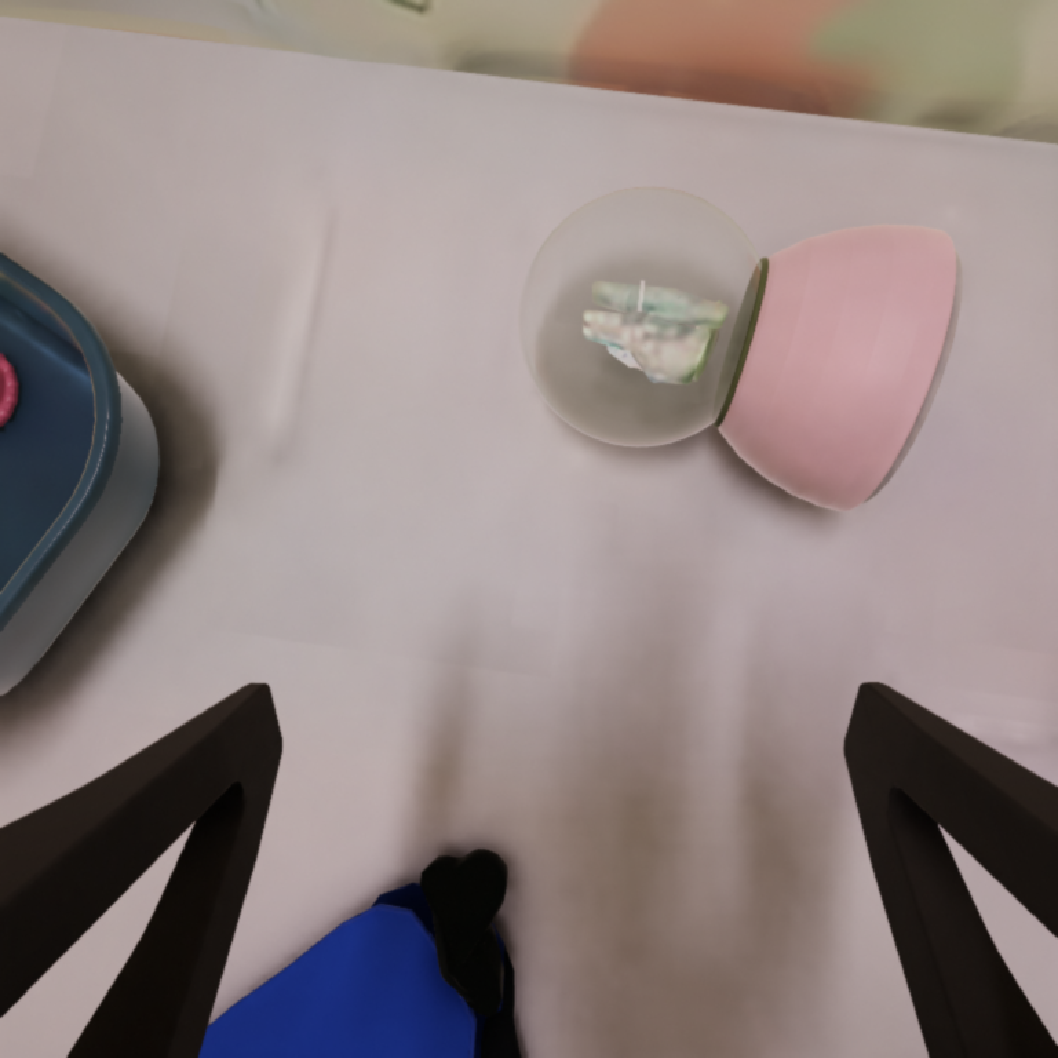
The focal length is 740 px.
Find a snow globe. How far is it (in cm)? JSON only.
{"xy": [799, 408], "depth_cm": 19.7}
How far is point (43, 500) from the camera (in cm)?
26.9
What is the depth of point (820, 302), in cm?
19.2
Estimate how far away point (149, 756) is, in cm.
8.8
